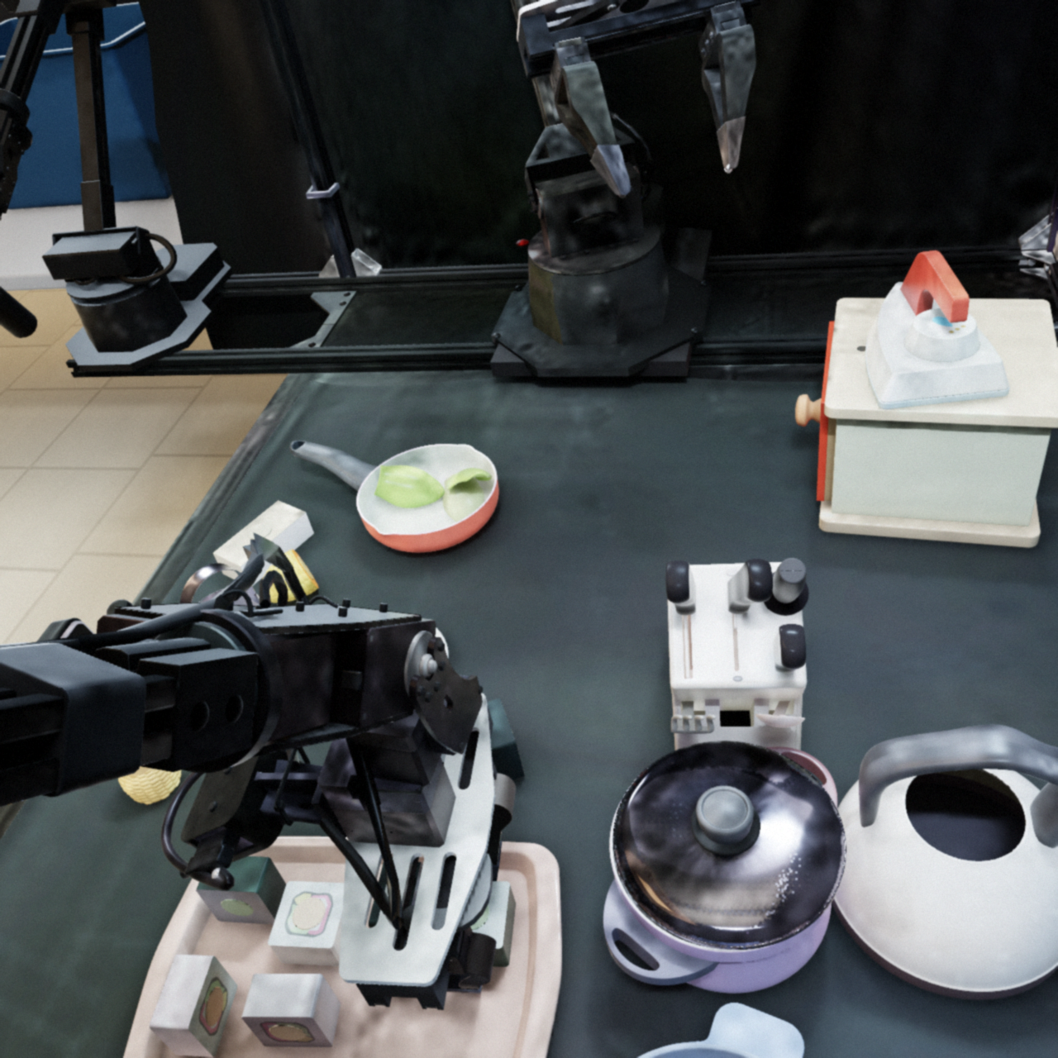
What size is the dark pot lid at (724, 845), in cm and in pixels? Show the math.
True size: about 11.2 cm
Edges: (613, 845), (846, 845)
Size in the image = 846 - 613 = 233 px
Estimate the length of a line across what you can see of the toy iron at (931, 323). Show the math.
True size: about 10.1 cm
Edges: (923, 252), (940, 403)
Size in the image = sqrt((940 - 923)^2 + (403 - 252)^2) = 152 px
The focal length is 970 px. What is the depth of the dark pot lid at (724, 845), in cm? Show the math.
Distance = focal length * true size / size in the image = 970 * 11.2 / 233 = 46.6 cm
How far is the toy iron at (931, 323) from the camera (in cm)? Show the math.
Distance = focal length * true size / size in the image = 970 * 10.1 / 152 = 64.5 cm
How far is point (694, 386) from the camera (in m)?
0.89
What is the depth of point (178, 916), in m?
0.55
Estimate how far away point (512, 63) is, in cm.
97.7
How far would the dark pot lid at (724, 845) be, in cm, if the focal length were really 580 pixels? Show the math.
Distance = focal length * true size / size in the image = 580 * 11.2 / 233 = 27.9 cm
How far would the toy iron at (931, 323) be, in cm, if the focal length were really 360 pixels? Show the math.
Distance = focal length * true size / size in the image = 360 * 10.1 / 152 = 23.9 cm
